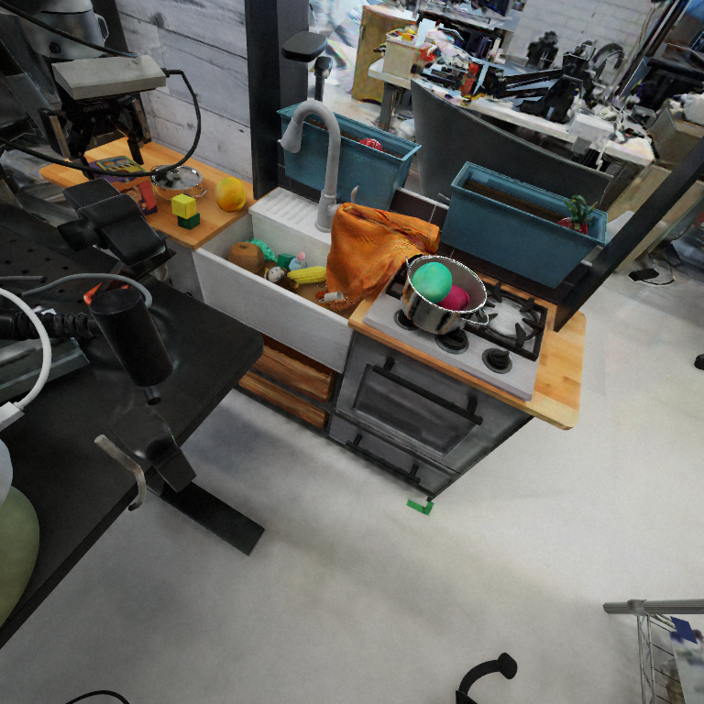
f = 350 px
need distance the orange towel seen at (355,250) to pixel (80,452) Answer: 464 mm
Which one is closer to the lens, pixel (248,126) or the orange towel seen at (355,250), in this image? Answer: The orange towel seen at (355,250)
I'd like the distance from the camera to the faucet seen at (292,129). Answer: 630 mm
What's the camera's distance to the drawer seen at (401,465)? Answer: 918 mm
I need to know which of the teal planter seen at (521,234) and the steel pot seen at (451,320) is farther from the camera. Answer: The teal planter
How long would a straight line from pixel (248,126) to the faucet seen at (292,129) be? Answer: 145 mm
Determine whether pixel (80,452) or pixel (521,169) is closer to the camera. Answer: Pixel (80,452)
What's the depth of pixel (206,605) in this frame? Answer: 790 mm
